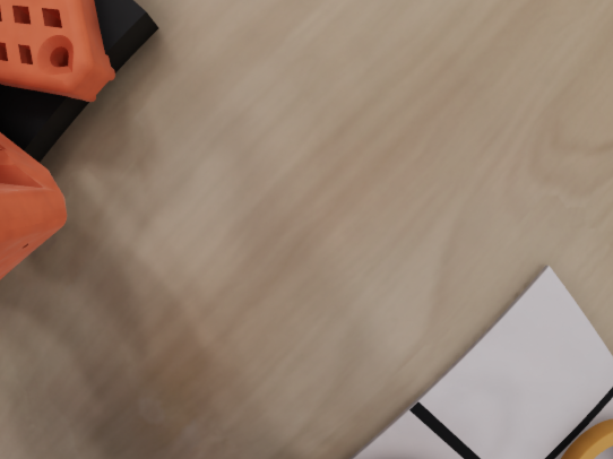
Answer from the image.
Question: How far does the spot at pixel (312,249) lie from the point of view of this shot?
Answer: 12.7 cm.

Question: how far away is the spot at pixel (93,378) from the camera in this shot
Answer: 12.7 cm.

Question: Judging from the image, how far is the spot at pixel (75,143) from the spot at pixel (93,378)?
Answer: 7.0 cm.

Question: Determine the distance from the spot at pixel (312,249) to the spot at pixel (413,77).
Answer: 5.5 cm.

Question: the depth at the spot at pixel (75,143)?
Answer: 11.9 cm.

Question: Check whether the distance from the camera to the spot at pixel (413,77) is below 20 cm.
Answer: Yes.

